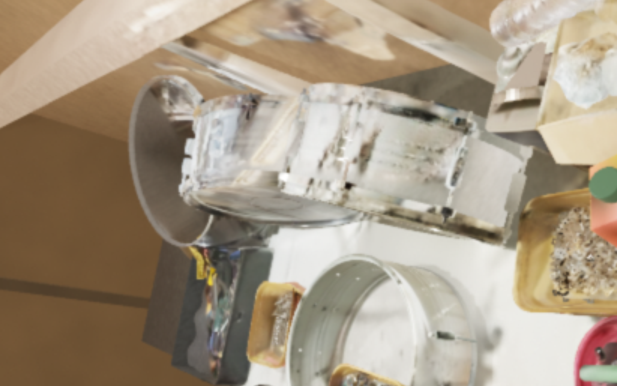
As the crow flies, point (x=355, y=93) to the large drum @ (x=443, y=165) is 14.7 cm.
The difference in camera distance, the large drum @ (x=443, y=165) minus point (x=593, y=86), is 19.8 cm.
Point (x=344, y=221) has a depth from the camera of 130.9 cm.
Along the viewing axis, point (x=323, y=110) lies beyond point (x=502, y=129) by 12.4 cm.
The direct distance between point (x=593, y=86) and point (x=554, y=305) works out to 33.8 cm.
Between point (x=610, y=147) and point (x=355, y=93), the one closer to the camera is point (x=610, y=147).
